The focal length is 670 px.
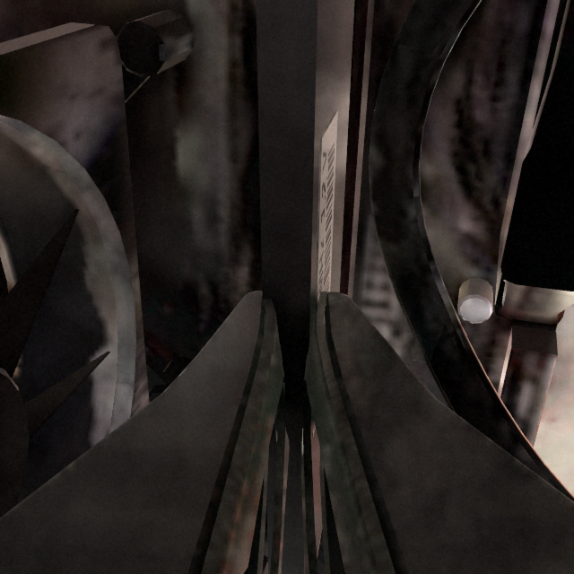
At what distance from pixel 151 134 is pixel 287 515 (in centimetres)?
7.4

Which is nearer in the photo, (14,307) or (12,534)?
(12,534)

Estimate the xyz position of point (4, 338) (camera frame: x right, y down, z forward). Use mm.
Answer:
(-39, 7, 92)

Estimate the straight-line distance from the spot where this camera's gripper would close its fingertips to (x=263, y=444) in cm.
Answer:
3.5

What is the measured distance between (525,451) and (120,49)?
8.7 cm

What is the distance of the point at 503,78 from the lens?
107 millimetres

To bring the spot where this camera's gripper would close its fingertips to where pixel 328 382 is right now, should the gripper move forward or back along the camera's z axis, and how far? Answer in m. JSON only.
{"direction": "back", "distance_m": 0.031}

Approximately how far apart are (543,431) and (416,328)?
7.4cm

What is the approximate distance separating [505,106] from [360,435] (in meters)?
0.076

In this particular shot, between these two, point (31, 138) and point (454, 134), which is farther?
point (454, 134)

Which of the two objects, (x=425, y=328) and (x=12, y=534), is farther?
(x=425, y=328)

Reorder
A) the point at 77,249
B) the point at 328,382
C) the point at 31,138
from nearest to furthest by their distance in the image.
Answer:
the point at 328,382 < the point at 31,138 < the point at 77,249

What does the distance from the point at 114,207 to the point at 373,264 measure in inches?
2.08

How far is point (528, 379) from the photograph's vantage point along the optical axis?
0.403ft

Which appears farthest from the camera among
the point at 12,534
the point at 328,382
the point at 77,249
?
the point at 77,249

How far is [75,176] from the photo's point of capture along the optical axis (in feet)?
0.302

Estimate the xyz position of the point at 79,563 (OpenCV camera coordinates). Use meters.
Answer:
(-0.011, 0.015, 0.037)

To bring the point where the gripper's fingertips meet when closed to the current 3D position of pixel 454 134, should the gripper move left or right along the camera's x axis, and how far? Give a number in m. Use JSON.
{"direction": "right", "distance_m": 0.028}

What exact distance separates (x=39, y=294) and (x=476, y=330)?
0.267 ft

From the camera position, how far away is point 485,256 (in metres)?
0.123

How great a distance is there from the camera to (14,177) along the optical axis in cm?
9.7

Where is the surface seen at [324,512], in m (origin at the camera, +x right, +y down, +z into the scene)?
(0.005, 0.028, 0.083)

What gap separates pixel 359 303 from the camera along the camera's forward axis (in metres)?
0.135

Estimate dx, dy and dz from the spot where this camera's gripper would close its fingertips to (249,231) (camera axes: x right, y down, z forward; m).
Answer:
(-0.008, -0.017, 0.040)

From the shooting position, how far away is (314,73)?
0.071 m

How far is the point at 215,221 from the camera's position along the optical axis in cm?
13.5

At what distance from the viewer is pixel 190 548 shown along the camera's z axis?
0.038m
